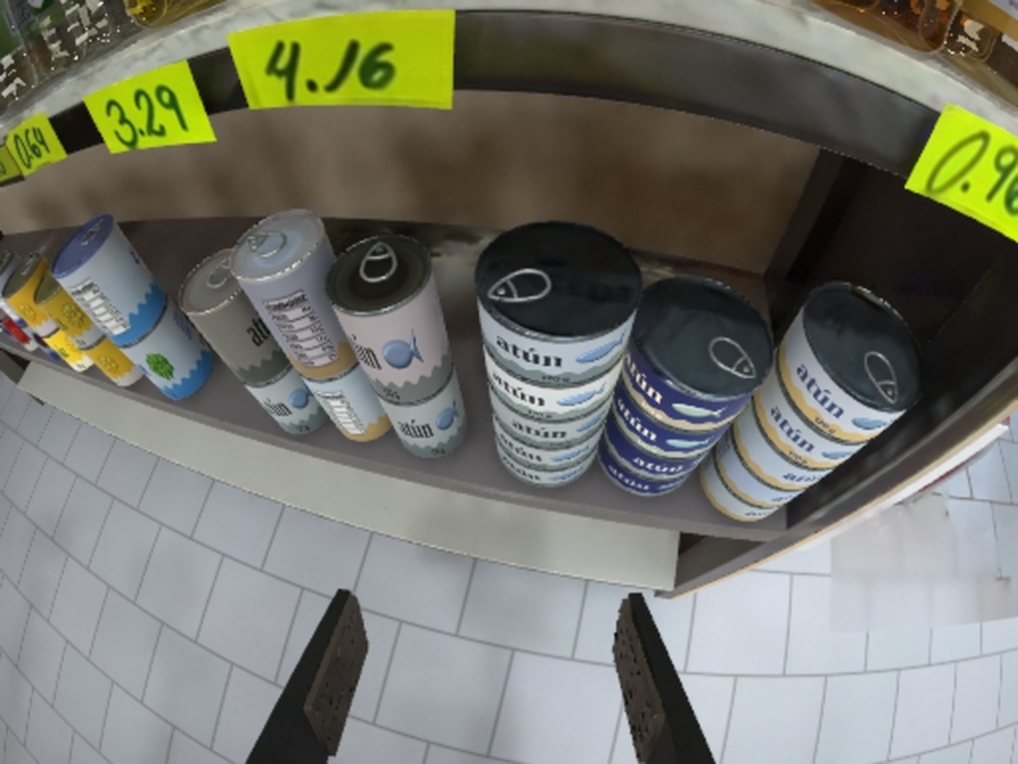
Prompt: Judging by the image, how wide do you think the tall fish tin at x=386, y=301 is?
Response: about 2.2 inches

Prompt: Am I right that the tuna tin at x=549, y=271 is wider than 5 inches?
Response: no

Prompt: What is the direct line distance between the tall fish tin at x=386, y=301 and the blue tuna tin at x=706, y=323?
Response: about 7.0 inches

